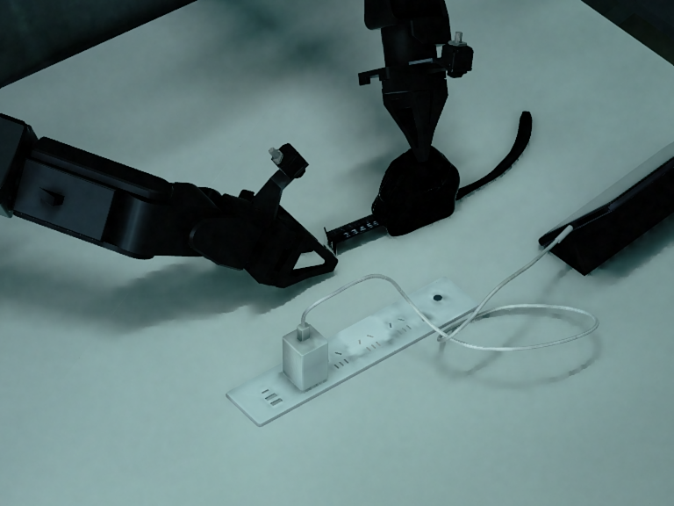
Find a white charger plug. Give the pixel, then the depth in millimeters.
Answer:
(307,353), 2705 millimeters

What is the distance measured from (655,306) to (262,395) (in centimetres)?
43.5

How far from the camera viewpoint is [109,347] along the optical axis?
2.79m

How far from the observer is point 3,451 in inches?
105.53

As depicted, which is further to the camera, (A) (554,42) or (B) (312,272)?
(A) (554,42)

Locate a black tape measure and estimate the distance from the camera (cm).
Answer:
(435, 185), 289.4 cm

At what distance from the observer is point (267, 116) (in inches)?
121.23

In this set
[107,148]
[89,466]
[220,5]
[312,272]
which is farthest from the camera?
[220,5]

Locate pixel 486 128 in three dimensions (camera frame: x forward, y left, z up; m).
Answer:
(3.063, -0.171, 0.142)

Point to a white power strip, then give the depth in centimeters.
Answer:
(404, 324), 281.3 centimeters

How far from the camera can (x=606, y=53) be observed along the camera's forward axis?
3169 mm

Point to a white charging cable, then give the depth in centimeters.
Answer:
(462, 322), 281.3 centimeters

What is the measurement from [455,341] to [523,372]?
0.278ft

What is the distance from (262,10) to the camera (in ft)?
10.60

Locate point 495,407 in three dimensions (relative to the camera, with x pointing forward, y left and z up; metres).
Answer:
(2.727, -0.161, -0.156)

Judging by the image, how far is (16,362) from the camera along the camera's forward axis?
9.107 ft

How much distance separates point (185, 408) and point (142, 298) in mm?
173

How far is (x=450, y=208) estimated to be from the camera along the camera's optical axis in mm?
2938

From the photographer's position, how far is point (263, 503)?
8.619ft

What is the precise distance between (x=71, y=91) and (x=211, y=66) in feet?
0.55
